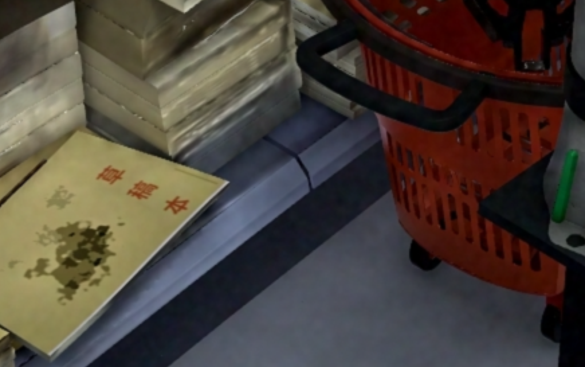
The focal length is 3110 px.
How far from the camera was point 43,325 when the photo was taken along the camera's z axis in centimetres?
268.0

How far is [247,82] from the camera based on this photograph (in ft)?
9.542

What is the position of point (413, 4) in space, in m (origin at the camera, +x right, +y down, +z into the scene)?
(0.117, -0.172, 2.987)

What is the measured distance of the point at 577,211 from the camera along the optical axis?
2.418m

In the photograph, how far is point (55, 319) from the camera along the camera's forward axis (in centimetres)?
268.6

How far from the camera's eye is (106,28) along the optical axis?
2830mm

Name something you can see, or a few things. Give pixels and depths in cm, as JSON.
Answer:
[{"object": "yellow notebook", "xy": [69, 262], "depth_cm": 274.5}]

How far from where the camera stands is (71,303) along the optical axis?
2702 mm

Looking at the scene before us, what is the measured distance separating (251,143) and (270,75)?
6.7 centimetres

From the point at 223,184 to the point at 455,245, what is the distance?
241 mm

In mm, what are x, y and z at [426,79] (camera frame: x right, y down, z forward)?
(120, -92, 2778)

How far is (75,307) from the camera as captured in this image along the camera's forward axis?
2698 millimetres

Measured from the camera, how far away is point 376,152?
3091 mm
